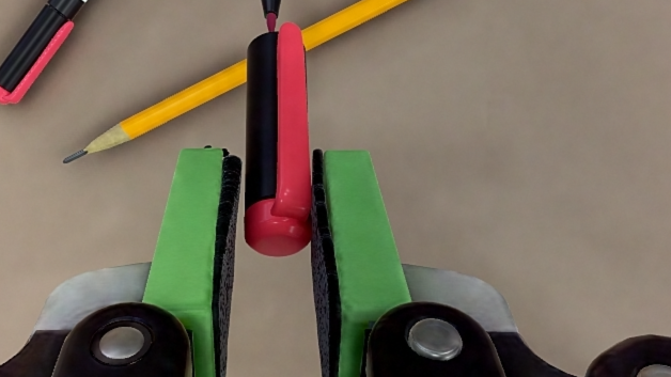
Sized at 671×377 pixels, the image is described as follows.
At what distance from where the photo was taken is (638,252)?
0.258 m

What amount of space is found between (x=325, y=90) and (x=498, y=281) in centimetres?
9.8

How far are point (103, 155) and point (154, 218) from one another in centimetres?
3.1

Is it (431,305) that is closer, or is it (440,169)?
(431,305)

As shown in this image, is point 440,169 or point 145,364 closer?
point 145,364

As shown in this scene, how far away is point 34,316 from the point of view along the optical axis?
234 millimetres

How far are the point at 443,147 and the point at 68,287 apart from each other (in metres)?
0.191

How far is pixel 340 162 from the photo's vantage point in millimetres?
95

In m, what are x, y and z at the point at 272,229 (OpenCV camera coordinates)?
(-0.009, 0.006, 0.090)

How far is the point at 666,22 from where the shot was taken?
0.835ft

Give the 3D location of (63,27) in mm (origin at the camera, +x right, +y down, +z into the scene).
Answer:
(-97, -58, 221)

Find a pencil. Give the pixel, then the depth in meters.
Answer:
(165,109), 0.228 meters

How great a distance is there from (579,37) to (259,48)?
0.179 m

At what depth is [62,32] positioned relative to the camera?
0.724 ft

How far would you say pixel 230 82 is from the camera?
231 millimetres

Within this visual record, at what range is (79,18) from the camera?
0.230 meters

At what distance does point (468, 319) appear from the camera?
6.4 centimetres

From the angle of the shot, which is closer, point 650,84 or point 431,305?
point 431,305
